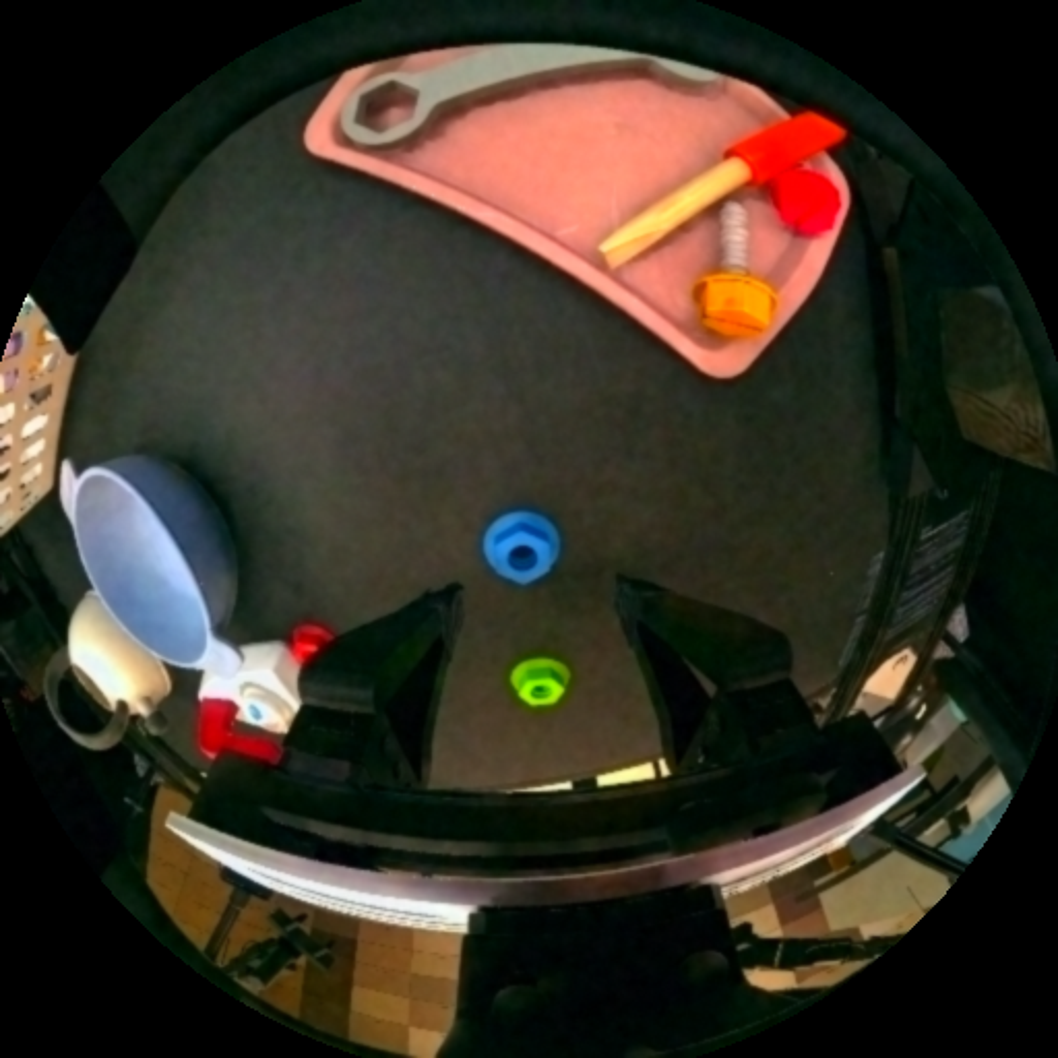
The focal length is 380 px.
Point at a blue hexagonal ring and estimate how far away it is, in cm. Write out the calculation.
Pixel: (544, 536)
Edge pixels: (496, 519), (547, 571)
Size in the image = √((547 − 496)² + (571 − 519)²) = 73 px
Actual size ≈ 3.2 cm
Depth = focal length × actual size / size in the image = 380 × 3.2 / 73 = 16.7 cm
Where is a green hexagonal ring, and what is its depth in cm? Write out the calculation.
Pixel: (532, 674)
Edge pixels: (510, 680), (568, 680)
Size in the image = 568 − 510 = 58 px
Actual size ≈ 3.4 cm
Depth = focal length × actual size / size in the image = 380 × 3.4 / 58 = 22.3 cm
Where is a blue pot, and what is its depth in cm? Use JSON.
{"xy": [158, 569], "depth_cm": 16.4}
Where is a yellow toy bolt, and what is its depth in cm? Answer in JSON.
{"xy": [736, 290], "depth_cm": 10.1}
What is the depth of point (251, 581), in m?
0.182
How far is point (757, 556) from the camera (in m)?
0.188
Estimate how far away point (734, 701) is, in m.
0.068
